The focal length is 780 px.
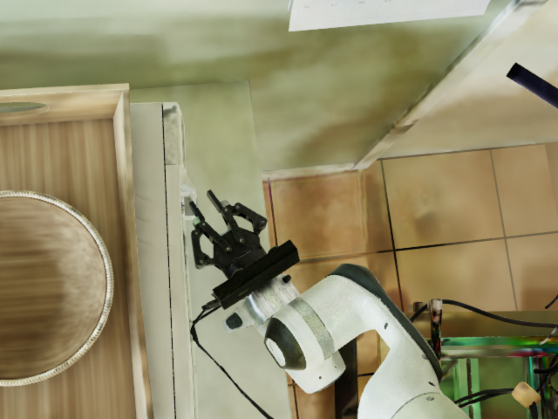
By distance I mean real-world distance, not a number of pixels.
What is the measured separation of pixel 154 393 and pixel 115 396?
52 millimetres

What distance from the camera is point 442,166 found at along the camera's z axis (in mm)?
2461

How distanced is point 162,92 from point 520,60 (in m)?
0.728

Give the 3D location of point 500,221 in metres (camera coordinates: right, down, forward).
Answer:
(0.695, 0.037, 2.454)

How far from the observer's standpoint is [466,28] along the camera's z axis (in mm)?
1325

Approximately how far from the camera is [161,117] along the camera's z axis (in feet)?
3.676

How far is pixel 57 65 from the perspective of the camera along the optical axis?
1270 millimetres

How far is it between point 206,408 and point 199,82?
23.06 inches

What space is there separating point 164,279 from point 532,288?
165.1cm

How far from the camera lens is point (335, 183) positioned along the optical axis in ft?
7.911

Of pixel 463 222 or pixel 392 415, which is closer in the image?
pixel 392 415

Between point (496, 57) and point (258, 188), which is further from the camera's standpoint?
point (496, 57)

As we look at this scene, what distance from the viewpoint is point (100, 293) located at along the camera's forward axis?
1.018 m

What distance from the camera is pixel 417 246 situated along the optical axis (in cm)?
240.9

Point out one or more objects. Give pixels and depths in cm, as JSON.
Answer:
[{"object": "wooden bowl", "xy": [17, 308], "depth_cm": 103.9}]

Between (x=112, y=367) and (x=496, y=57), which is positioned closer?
(x=112, y=367)

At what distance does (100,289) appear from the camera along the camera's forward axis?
102.0 centimetres

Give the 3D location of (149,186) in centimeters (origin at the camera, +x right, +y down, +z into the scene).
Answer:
(-18.2, -3.3, 110.3)
